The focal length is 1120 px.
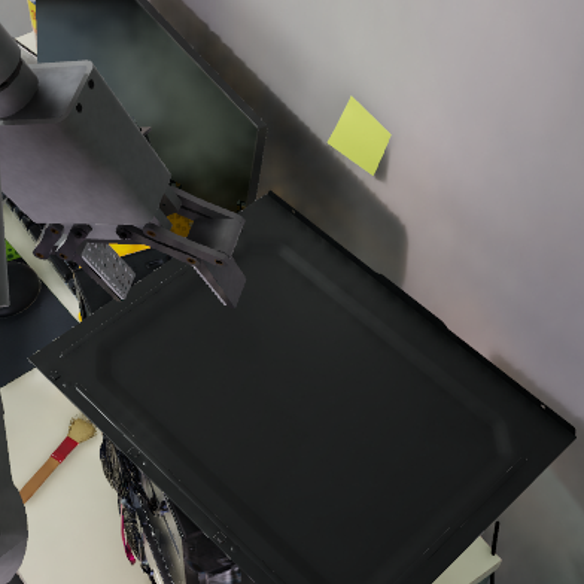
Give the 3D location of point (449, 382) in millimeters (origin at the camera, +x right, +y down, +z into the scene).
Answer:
(145, 83, 1028)

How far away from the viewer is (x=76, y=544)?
4.480 feet

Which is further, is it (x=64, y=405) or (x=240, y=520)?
(x=64, y=405)

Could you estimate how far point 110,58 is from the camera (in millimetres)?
1486

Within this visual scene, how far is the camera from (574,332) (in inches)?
46.27

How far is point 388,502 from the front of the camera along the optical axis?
3.126ft

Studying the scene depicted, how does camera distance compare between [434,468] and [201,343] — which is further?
[201,343]

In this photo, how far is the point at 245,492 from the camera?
953 millimetres

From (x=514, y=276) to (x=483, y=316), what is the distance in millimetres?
103

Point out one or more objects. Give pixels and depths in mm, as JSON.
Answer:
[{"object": "wooden brush", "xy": [75, 432], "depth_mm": 1449}, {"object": "yellow sticky note", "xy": [356, 139], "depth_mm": 1345}, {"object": "black side panel", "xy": [337, 443], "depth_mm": 987}]

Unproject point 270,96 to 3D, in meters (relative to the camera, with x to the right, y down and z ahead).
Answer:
(-0.029, -0.262, 1.508)

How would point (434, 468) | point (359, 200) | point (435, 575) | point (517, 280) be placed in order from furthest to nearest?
point (359, 200)
point (517, 280)
point (434, 468)
point (435, 575)

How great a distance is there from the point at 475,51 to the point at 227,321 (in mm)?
359

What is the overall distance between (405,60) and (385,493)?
19.37 inches

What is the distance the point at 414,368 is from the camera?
1.039m

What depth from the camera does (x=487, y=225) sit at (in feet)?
4.000

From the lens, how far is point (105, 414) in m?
0.988

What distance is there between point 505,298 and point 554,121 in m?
0.264
